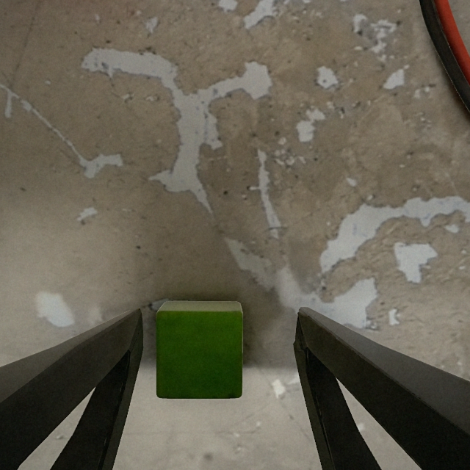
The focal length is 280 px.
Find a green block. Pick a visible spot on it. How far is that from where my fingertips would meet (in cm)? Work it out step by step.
Where the fingertips would meet: pixel (218, 328), depth: about 9.4 cm
Green block: pixel (216, 372), depth: about 9.3 cm
Ahead = object depth - fingertip depth = 9.3 - 9.4 = -0.1 cm
Right of the fingertips: about -0.1 cm
Down from the fingertips: about 1.4 cm
Distance = sqrt(ahead^2 + right^2 + down^2) = sqrt((-0.1)^2 + (-0.1)^2 + 1.4^2) = 1.4 cm
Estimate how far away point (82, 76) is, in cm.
10.6
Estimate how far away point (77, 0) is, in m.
0.106
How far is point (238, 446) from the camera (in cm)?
10.9
